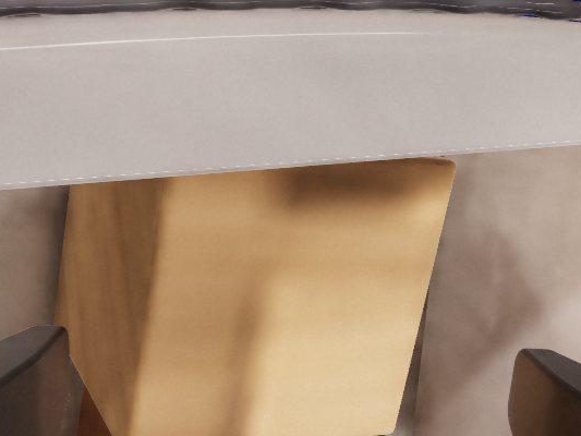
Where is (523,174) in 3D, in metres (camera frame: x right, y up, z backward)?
(0.050, 0.009, -0.175)

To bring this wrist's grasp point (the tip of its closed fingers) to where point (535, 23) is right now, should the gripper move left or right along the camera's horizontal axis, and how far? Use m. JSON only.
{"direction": "right", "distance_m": 0.028}

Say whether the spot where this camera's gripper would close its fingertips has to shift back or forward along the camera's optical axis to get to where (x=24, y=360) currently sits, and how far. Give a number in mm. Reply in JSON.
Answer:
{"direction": "back", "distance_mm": 20}

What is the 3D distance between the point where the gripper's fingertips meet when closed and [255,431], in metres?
0.026

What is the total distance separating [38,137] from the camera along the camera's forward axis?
71mm

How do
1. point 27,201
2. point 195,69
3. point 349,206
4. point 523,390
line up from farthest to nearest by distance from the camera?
point 27,201 → point 349,206 → point 523,390 → point 195,69

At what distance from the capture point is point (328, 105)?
0.273ft

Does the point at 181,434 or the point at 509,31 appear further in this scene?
the point at 181,434

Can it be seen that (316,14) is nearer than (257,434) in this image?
Yes

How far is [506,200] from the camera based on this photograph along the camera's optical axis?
18.0 cm

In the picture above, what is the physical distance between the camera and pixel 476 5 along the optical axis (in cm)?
10.3

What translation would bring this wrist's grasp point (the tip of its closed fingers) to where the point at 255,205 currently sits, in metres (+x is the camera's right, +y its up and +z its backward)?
(-0.005, 0.023, -0.009)

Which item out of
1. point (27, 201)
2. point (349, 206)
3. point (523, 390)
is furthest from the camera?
point (27, 201)

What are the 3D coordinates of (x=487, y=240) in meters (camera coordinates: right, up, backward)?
(0.045, -0.005, -0.186)

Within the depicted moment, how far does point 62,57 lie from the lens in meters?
0.070

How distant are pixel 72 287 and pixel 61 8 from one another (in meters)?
0.080

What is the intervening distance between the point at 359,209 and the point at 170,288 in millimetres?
32

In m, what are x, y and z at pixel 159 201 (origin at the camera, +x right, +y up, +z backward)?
(-0.018, 0.002, -0.112)

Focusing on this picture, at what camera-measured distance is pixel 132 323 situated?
12.0 centimetres

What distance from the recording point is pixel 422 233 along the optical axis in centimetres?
13.4

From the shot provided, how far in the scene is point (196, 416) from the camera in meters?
0.124

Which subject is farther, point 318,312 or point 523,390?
point 318,312

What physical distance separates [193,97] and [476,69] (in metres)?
0.033

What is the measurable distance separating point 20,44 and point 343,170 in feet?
0.207

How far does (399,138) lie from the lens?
8.9 centimetres

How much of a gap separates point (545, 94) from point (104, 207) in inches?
2.87
